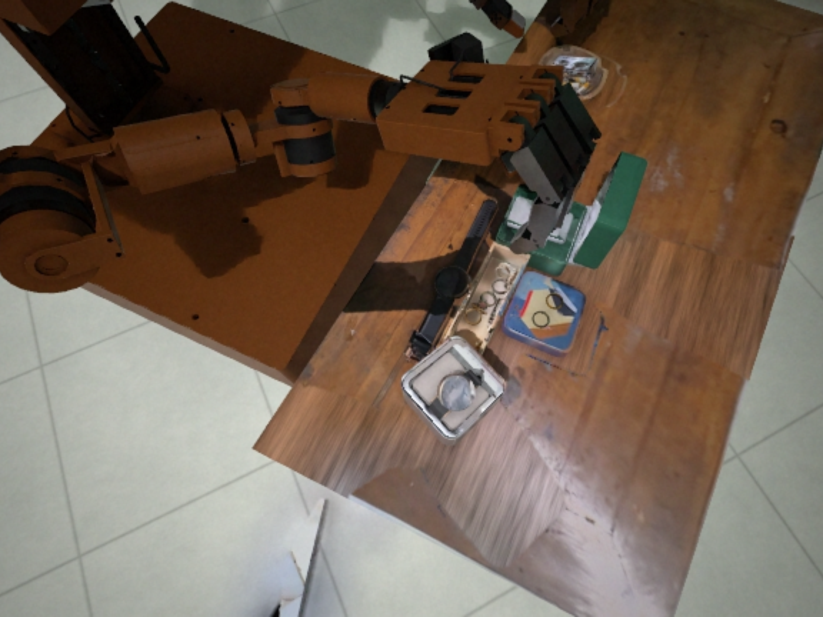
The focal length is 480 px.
Any idea how wide the patterned tin seen at (516,322) is? (Unit: centimetres)
8.9 centimetres

How far away from the viewer does the black smartwatch seen at (459,280) sit? (Unit: centimetres)
62.7 centimetres

What's the range from the camera to the open watch tin seen at (480,370)? (Unit: centimetres)
54.4 centimetres

